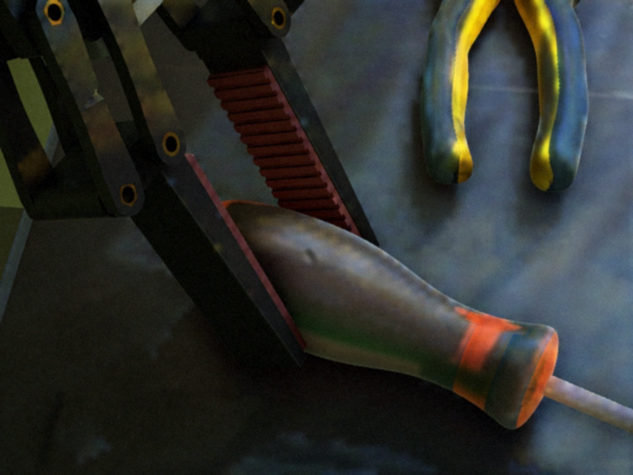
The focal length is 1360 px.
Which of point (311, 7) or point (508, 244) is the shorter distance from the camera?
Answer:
Comparing how far point (311, 7) and point (508, 244) are from the camera, the nearer is point (508, 244).
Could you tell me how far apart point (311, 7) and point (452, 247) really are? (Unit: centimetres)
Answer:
The direct distance between point (311, 7) and point (452, 247) works out to 13.0 cm.
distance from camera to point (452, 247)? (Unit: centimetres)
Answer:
The depth of point (452, 247) is 42.9 cm.
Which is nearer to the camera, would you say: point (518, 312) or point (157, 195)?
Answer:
Between point (518, 312) and point (157, 195), the one more in the foreground is point (157, 195).
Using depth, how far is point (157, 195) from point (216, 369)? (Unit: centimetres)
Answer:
Point (216, 369) lies at a distance from point (157, 195) of about 7.1 cm.
